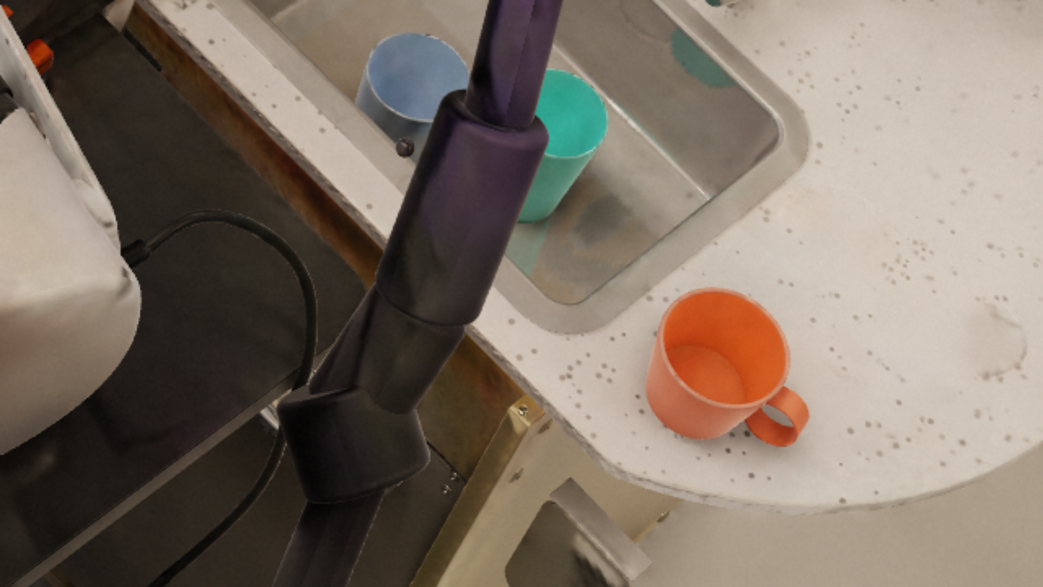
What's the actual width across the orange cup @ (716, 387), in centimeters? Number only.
6
